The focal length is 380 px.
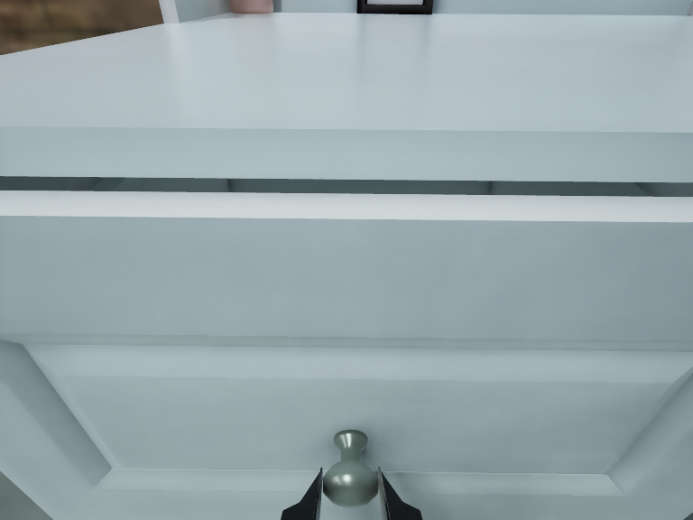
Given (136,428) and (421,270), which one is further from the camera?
(136,428)

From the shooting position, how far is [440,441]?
0.570 ft

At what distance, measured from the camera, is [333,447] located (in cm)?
17.8

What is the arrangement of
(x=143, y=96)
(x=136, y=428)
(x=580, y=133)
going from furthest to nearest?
(x=136, y=428) > (x=143, y=96) > (x=580, y=133)

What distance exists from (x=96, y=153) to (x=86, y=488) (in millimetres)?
196

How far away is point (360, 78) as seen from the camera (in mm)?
163

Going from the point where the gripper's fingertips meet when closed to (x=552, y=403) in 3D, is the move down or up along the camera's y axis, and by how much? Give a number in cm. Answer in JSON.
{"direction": "up", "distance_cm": 3.4}

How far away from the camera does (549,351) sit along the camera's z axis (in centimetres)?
14.5

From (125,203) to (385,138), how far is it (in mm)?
79

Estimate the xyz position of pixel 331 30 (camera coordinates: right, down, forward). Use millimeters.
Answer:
(-14, -208, 343)

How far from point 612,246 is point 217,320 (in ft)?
0.414

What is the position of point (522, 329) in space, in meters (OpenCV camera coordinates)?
(0.061, 0.024, 0.131)

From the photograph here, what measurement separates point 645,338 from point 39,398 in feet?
0.788

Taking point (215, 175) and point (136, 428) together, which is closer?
point (215, 175)

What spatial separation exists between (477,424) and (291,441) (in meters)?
0.084

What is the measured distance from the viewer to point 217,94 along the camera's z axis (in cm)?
13.7

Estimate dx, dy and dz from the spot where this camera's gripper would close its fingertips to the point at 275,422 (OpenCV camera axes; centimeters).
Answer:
(-3.3, -2.1, 0.0)

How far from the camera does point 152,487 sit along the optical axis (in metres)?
0.205

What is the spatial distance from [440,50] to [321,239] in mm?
191

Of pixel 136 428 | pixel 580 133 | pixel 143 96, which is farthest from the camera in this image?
pixel 136 428

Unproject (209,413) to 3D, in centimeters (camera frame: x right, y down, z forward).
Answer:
(-5.9, 6.6, 16.3)

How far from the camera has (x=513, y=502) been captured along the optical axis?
0.210 metres

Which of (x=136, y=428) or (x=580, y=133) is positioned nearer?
(x=580, y=133)

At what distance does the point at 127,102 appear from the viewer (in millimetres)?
127

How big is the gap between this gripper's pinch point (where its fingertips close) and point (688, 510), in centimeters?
20.4

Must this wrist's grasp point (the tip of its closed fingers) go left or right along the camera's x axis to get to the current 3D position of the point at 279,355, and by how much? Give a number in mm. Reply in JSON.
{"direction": "left", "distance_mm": 28}

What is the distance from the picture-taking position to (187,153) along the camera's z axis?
0.356 feet
